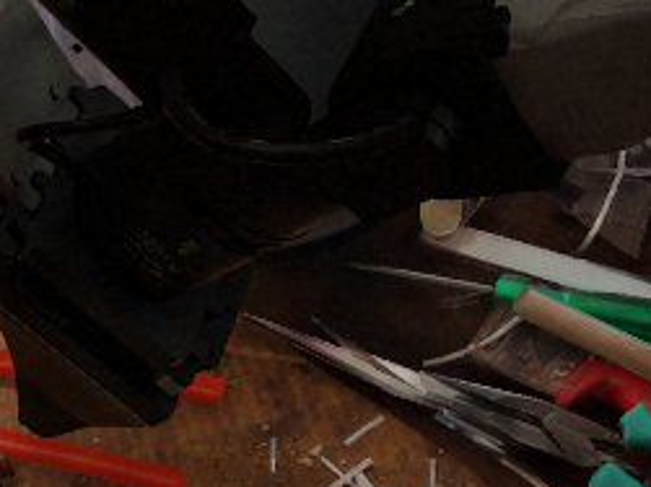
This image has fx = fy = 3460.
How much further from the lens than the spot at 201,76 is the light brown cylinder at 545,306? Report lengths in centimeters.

20.5 centimeters

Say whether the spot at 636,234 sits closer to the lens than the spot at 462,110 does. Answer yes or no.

No

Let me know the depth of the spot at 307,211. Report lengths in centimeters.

108.1 centimeters

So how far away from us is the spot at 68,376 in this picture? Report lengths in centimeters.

116.5 centimeters

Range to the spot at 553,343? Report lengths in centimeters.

127.3 centimeters

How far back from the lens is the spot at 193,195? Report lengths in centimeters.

109.9 centimeters

